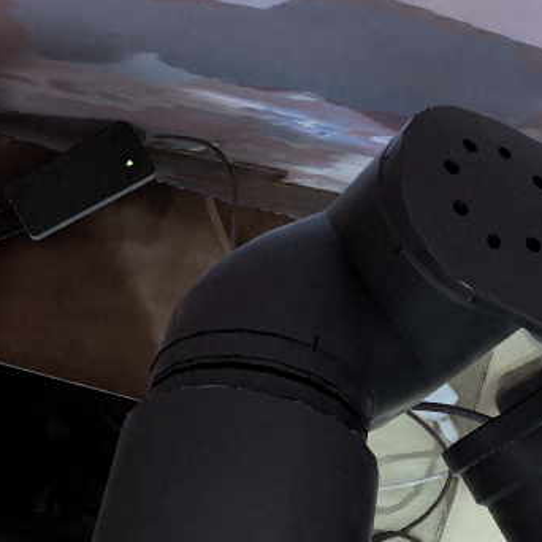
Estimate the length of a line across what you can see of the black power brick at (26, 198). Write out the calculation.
Physical size ≈ 4.1 cm
Edge pixels: (15, 179), (47, 234)
Size in the image = √((47 - 15)² + (234 - 179)²) = 64 px
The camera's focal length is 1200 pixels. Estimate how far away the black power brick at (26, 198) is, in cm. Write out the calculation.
Distance = focal length × physical size / size in the image = 1200 × 4.1 / 64 = 76.9 cm
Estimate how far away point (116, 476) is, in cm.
36.7
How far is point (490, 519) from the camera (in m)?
0.86
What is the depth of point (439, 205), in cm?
37.9
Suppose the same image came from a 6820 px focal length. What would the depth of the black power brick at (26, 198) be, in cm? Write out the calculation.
Distance = focal length × physical size / size in the image = 6820 × 4.1 / 64 = 436.9 cm
